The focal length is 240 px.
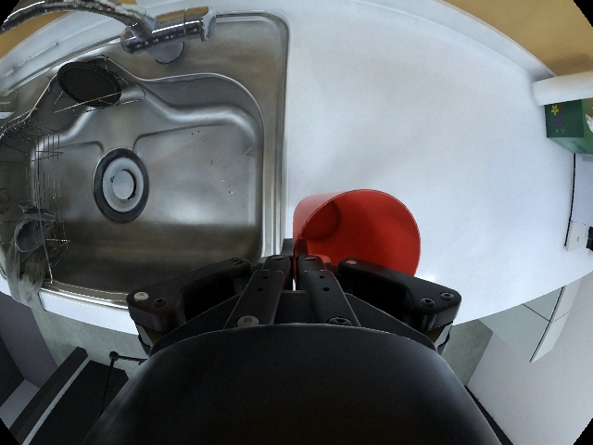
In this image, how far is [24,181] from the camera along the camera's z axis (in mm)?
399

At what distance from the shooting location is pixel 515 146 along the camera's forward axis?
1.170ft

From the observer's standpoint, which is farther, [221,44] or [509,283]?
[509,283]

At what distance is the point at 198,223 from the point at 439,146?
51.5cm

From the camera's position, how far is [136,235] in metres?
0.522

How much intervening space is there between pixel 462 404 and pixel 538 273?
806 mm

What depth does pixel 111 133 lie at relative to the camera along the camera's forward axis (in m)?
0.468

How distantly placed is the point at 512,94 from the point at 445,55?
20.8 centimetres

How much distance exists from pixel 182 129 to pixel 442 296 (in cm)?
56.2

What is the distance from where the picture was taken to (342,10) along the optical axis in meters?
0.284

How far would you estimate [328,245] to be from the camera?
0.282 metres

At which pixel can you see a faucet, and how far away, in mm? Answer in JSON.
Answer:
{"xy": [153, 35], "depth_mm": 208}

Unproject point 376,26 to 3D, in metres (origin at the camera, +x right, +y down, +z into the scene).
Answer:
(0.130, -0.319, 0.293)

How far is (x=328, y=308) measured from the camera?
0.220 ft

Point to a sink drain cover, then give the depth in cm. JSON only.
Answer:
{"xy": [131, 189], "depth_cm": 52.4}

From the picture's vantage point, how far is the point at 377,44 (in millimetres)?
301

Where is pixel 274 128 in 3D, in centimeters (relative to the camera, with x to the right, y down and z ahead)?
(-3.1, -13.4, 33.0)

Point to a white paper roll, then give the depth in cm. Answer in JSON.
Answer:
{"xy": [544, 98], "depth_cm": 30.4}

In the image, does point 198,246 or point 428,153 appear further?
point 198,246

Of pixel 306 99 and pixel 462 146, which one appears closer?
pixel 306 99
